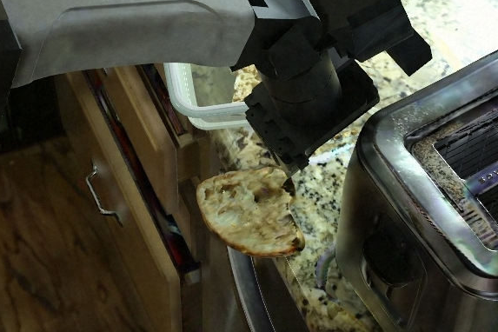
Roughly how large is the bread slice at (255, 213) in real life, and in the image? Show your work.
Real size ≈ 7.7 cm
Edges: (206, 223), (289, 207)
Apparent size = √((289 − 206)² + (223 − 207)²) = 85 px
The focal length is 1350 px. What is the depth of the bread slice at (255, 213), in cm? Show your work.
Depth = focal length × real size ÷ apparent size = 1350 × 7.7 ÷ 85 = 122.3 cm
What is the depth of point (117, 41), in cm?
91.5
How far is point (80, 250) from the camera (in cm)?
223.4
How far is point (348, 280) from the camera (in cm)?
116.4
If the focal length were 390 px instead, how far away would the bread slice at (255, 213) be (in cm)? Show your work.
Depth = focal length × real size ÷ apparent size = 390 × 7.7 ÷ 85 = 35.3 cm
